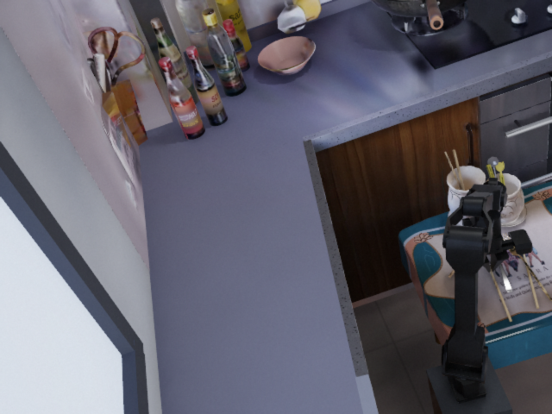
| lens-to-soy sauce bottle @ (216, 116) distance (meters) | 1.75 |
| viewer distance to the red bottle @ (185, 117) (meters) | 1.70 |
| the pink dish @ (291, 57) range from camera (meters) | 1.92 |
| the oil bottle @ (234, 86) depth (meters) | 1.84 |
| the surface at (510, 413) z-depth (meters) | 1.32 |
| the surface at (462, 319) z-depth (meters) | 1.24 |
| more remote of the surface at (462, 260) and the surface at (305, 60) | surface at (305, 60) |
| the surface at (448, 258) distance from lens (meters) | 1.19 |
